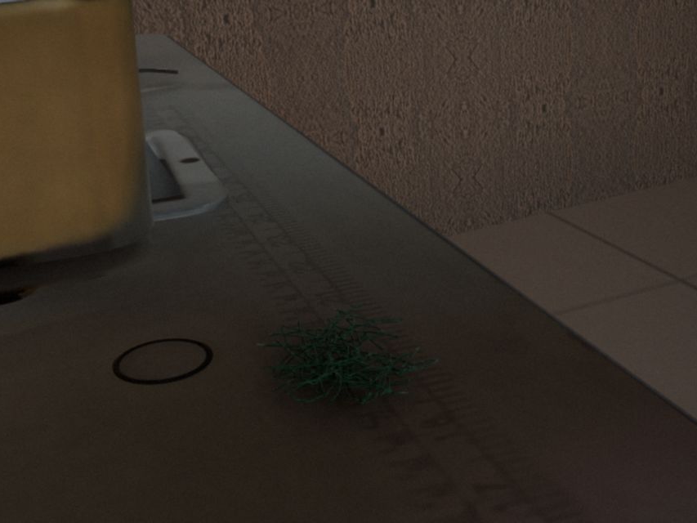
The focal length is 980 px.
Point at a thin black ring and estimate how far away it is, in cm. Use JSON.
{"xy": [163, 363], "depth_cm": 23.7}
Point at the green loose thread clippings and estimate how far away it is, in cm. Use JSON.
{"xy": [342, 367], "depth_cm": 21.0}
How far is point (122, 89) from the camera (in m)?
0.275
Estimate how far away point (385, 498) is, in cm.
18.0
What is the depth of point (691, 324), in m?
1.730
